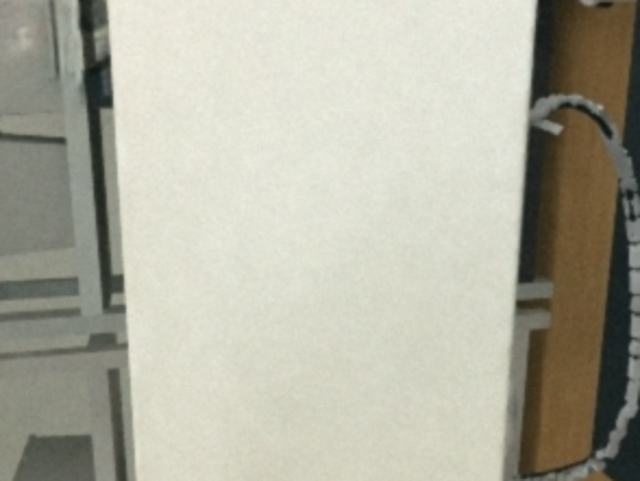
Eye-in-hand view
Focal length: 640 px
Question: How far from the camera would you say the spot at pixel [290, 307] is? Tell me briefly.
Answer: The estimated depth of the spot at pixel [290, 307] from the camera is 3.9 inches.

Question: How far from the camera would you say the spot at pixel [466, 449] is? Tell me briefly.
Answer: The estimated depth of the spot at pixel [466, 449] from the camera is 4.0 inches.

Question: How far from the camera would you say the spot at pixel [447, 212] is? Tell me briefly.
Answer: The estimated depth of the spot at pixel [447, 212] from the camera is 3.7 inches.

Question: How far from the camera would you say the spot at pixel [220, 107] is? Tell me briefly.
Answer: The estimated depth of the spot at pixel [220, 107] from the camera is 3.6 inches.

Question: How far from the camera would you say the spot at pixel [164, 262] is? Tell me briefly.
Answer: The estimated depth of the spot at pixel [164, 262] from the camera is 3.8 inches.

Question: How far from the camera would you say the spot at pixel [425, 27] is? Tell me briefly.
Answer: The estimated depth of the spot at pixel [425, 27] from the camera is 3.6 inches.

